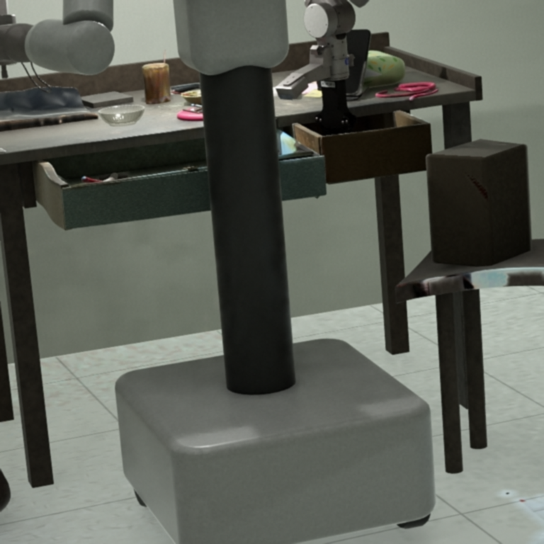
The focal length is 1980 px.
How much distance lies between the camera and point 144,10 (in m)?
4.716

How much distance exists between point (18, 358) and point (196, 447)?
26.02 inches

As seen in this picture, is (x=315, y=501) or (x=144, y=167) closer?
(x=315, y=501)

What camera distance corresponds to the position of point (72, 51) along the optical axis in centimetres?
320.1

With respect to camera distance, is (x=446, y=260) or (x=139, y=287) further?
(x=139, y=287)

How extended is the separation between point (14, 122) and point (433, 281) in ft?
3.031

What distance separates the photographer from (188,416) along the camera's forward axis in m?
3.525

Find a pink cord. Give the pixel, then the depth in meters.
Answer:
(421, 86), 4.093 meters

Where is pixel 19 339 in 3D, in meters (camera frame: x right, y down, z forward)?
(-0.497, 0.133, 3.891)

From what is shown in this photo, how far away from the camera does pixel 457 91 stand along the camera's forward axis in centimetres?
403.7

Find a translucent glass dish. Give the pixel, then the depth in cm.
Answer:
(130, 113), 392.5 cm

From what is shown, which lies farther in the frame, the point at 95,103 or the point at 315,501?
the point at 95,103

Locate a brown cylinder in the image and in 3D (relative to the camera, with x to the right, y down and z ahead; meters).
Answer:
[151,83], at (-0.253, -0.396, 4.162)

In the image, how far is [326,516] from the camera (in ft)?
11.318

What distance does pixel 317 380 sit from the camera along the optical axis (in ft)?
12.019

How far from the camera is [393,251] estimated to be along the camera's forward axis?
180.34 inches

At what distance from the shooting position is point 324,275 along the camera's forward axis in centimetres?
501.0

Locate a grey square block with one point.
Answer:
[93, 100]

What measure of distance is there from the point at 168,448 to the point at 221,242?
0.398 metres

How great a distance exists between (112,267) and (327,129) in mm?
1099

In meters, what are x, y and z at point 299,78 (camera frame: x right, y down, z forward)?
(0.053, -0.368, 3.771)
